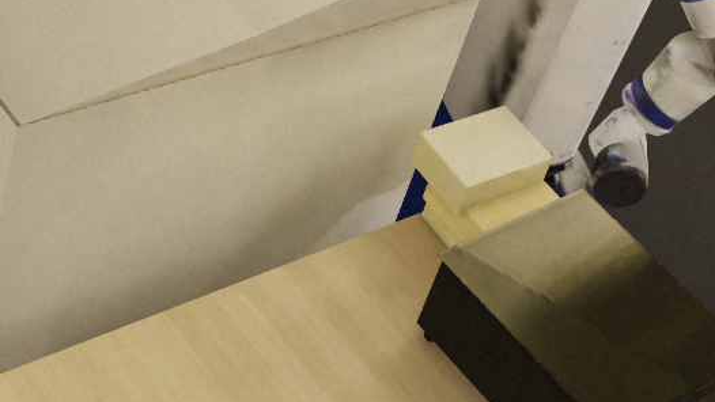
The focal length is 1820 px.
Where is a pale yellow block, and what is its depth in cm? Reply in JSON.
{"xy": [453, 165], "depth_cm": 247.6}
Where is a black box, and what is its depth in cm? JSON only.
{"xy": [581, 346], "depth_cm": 224.7}
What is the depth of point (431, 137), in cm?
250.6
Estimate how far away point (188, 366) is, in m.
2.27
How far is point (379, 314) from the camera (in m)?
2.44
